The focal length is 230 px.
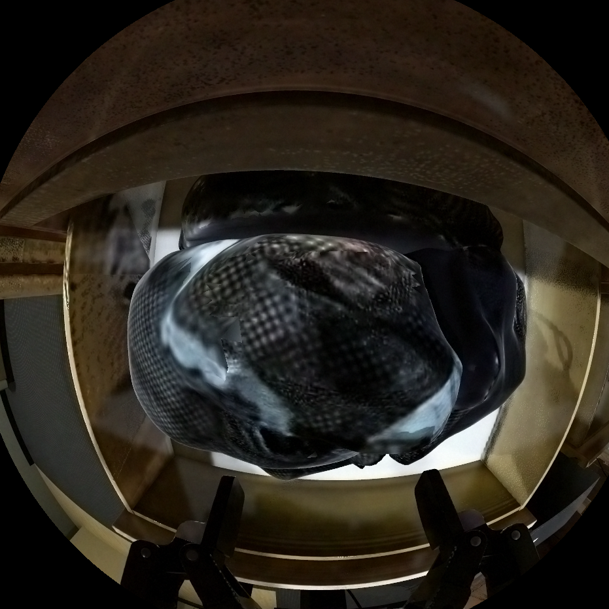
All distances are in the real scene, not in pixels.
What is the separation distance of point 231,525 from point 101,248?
26.6 cm

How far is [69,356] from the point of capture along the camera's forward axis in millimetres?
144

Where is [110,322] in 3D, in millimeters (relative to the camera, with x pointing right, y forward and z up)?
(-222, 201, -20)

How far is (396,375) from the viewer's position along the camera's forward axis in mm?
102

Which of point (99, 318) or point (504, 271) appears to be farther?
point (99, 318)

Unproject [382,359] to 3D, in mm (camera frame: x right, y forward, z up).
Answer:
(37, 105, -26)

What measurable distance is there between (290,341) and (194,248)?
129 mm

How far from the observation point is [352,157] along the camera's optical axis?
2.69 inches

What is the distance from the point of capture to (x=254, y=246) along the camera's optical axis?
14.4 cm

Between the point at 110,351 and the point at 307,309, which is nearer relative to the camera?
the point at 307,309

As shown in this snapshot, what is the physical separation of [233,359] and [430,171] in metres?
0.130

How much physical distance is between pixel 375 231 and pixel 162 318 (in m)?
0.181

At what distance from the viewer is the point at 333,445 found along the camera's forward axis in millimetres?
138

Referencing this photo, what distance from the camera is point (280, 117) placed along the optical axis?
0.160 feet

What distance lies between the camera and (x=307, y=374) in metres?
0.112

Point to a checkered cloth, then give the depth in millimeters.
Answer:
(343, 343), 112 millimeters

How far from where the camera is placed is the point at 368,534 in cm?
18.5

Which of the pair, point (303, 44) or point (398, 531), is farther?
point (398, 531)
